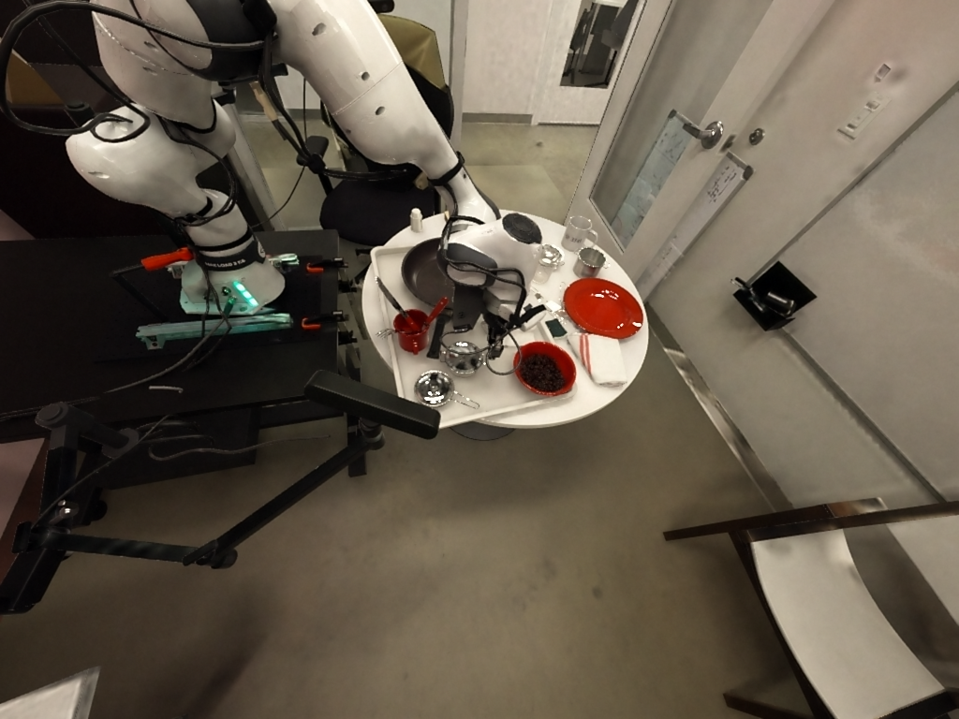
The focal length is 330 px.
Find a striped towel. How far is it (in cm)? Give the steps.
Location: (594, 352)
Edge pixels: (587, 333), (622, 385)
Apparent size = √((622 - 587)² + (385 - 333)²) = 63 px
True size ≈ 17.1 cm
Distance = focal length · true size / apparent size = 330 · 17.1 / 63 = 89.6 cm
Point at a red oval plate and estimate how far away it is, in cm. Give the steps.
Location: (603, 298)
Edge pixels: (562, 299), (643, 316)
Apparent size = √((643 - 562)² + (316 - 299)²) = 83 px
True size ≈ 25.9 cm
Distance = focal length · true size / apparent size = 330 · 25.9 / 83 = 103.0 cm
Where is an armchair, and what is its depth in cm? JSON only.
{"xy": [877, 670], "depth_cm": 89.4}
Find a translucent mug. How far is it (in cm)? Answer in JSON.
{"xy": [578, 229], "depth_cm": 112.5}
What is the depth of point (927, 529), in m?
0.95
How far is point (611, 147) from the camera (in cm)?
192.5
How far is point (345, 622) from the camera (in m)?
1.11
